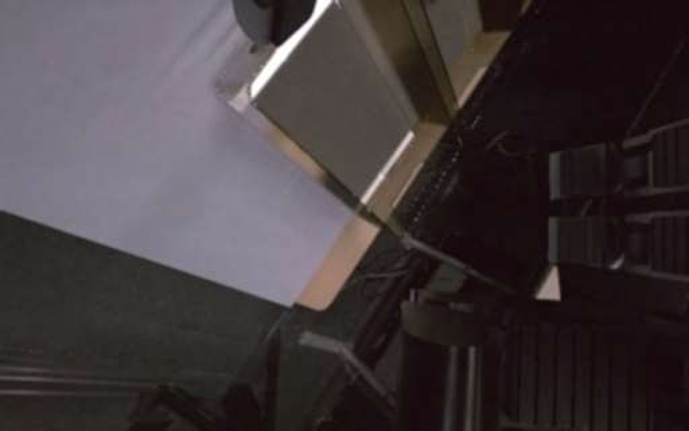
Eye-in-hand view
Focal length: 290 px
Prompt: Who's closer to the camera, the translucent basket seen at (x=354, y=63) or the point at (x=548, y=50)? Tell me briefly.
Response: The translucent basket seen at (x=354, y=63), it seems.

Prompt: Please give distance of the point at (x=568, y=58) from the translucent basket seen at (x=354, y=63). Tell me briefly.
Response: 149.7 centimetres or so.

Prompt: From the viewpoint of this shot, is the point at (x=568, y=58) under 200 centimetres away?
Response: Yes

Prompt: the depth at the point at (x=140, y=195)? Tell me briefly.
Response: Close to 23.6 centimetres.

